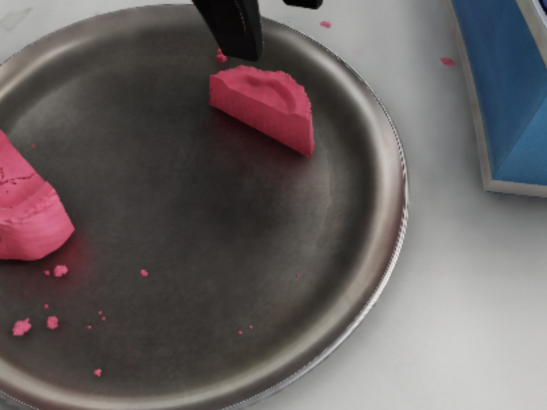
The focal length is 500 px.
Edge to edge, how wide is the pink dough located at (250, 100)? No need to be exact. Roughly 0.03 meters.
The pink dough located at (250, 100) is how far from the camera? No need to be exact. Roughly 0.25 meters.
